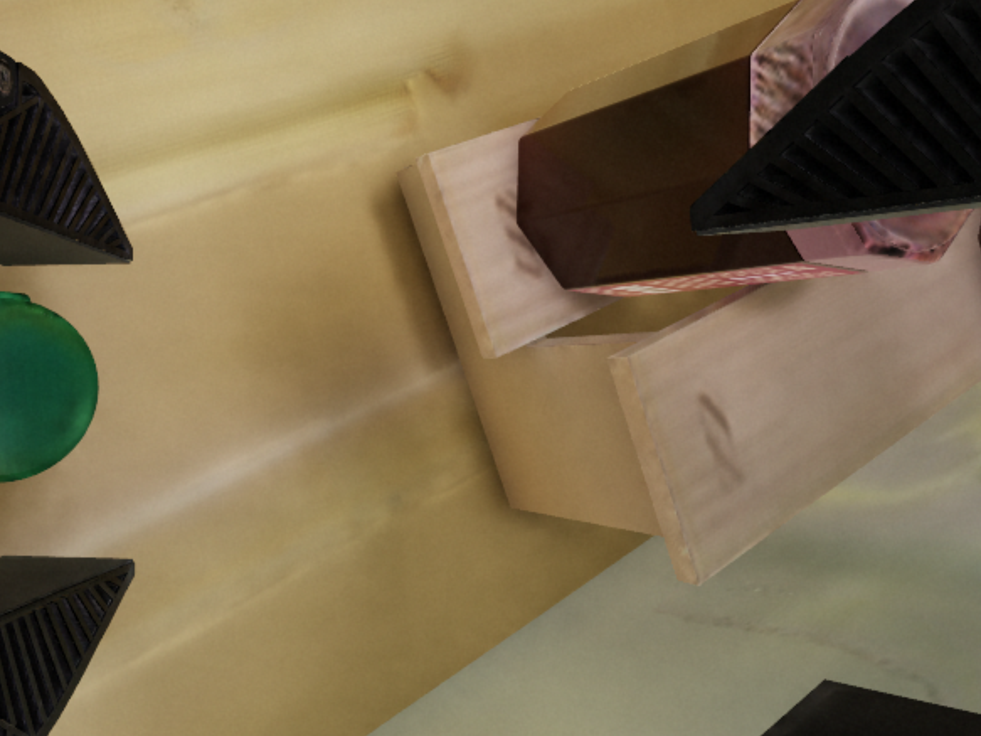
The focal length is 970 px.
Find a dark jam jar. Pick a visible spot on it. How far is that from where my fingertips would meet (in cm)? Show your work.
Where the fingertips would meet: pixel (79, 408), depth ≈ 19.4 cm
Dark jam jar: pixel (648, 117), depth ≈ 25.6 cm
Forward = object depth - fingertip depth = 25.6 - 19.4 = 6.2 cm
Right of the fingertips ≈ 12.6 cm
Down from the fingertips ≈ -7.2 cm
Straight-line distance = √(forward² + right² + down²) = √(6.2² + 12.6² + (-7.2)²) = 15.8 cm
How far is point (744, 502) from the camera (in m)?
0.27
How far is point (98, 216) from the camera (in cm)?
17.8
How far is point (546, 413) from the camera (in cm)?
32.3
